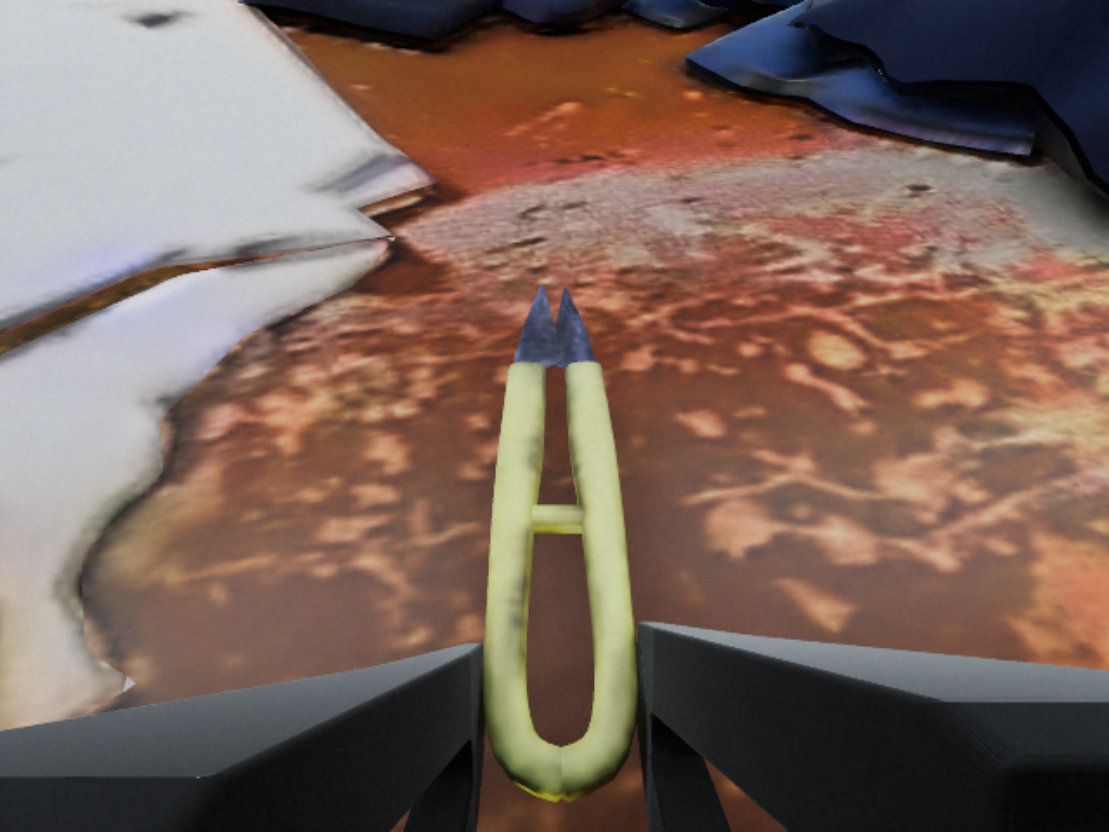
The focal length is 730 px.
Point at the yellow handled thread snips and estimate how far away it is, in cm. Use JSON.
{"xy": [551, 777], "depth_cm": 8.5}
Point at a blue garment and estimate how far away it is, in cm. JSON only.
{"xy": [771, 49], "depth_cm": 29.2}
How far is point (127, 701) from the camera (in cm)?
12.3
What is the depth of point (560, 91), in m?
0.29
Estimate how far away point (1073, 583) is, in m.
0.14
